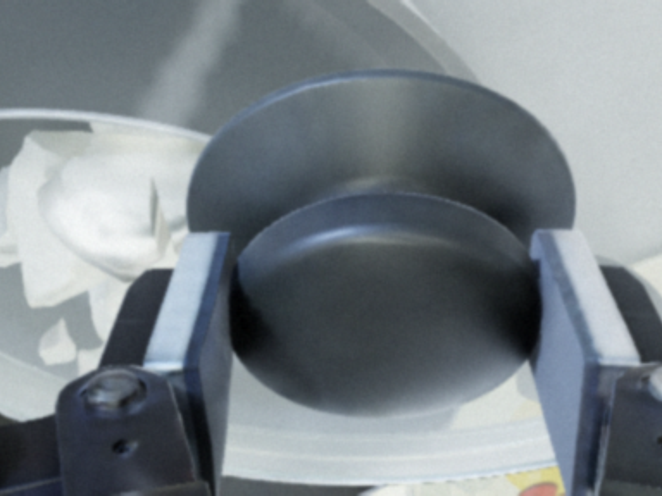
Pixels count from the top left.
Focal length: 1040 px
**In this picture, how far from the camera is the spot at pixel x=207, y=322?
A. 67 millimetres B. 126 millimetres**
B

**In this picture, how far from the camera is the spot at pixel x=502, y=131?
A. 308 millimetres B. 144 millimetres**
B

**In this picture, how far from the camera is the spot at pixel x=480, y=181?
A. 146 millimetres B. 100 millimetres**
A

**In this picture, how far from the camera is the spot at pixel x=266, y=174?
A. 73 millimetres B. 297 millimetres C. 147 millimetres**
C

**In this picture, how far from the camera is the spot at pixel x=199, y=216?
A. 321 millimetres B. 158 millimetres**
B

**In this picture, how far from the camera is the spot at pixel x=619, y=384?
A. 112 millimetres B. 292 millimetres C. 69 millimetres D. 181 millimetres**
A

